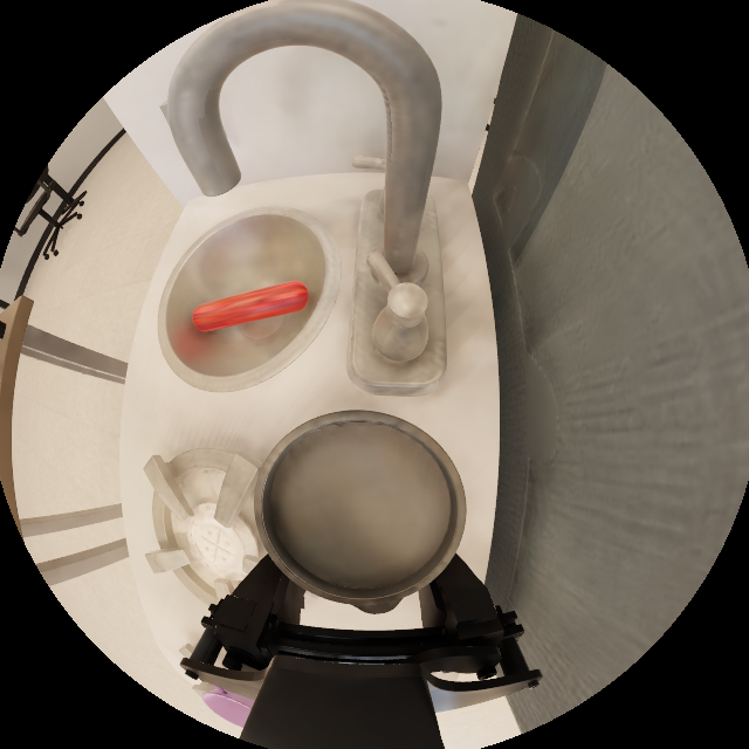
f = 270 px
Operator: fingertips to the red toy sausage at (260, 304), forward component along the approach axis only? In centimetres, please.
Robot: Roughly 10.8 cm
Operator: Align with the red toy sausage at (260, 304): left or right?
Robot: Left
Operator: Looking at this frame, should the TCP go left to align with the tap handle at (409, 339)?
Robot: No
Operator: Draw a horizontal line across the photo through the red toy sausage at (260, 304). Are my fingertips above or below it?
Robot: Below
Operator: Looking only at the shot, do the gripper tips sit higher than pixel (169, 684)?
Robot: Yes
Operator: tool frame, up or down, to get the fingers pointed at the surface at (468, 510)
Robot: Down
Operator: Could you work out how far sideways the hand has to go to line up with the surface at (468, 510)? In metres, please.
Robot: Right by 0.062 m
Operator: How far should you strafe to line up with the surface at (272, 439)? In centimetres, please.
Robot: Left by 5.7 cm
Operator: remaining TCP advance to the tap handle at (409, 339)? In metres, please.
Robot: Roughly 0.039 m
